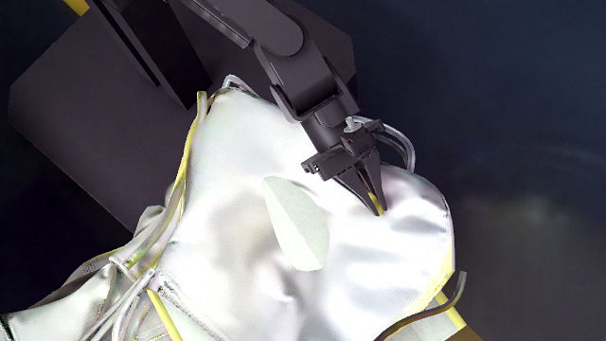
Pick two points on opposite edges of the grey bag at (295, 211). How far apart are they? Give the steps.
Real span ≈ 12.7 cm
Edge pixels: (285, 179), (314, 269)
Span in pixels = √((314 − 285)² + (269 − 179)²) = 95 px
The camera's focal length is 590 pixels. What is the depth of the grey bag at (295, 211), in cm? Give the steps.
Distance from the camera = focal length × real span ÷ span in pixels = 590 × 12.7 ÷ 95 = 78.9 cm
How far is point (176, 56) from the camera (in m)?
1.107
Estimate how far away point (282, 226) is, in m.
0.763
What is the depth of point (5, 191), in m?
1.510
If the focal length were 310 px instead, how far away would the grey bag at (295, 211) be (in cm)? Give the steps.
Distance from the camera = focal length × real span ÷ span in pixels = 310 × 12.7 ÷ 95 = 41.4 cm
